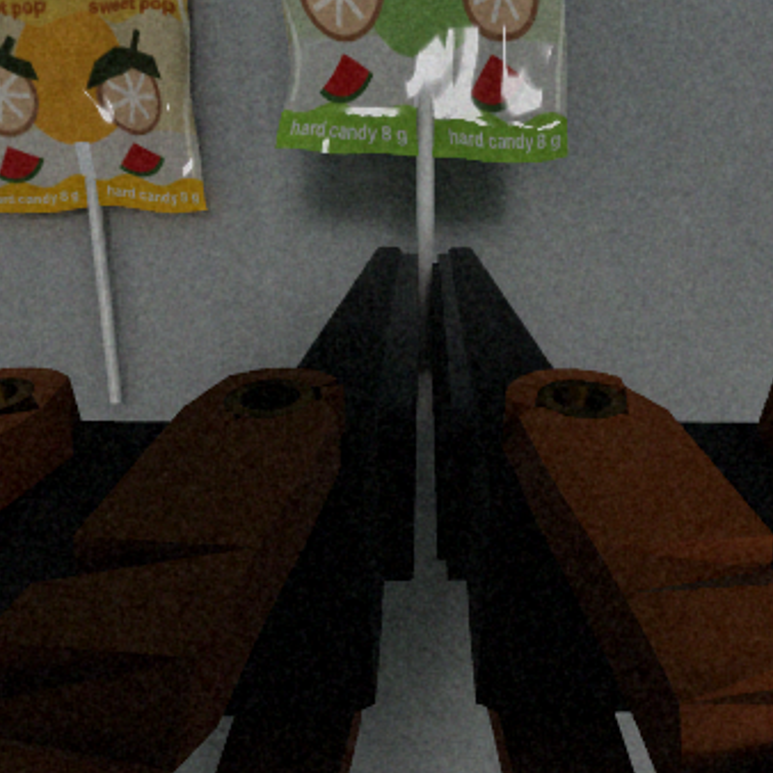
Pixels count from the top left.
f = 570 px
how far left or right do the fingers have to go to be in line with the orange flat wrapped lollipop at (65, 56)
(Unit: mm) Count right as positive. -85
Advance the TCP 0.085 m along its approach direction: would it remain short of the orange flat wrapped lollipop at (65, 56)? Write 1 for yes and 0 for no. 0
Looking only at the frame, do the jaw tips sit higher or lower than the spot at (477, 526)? higher
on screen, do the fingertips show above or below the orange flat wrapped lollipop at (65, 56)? below
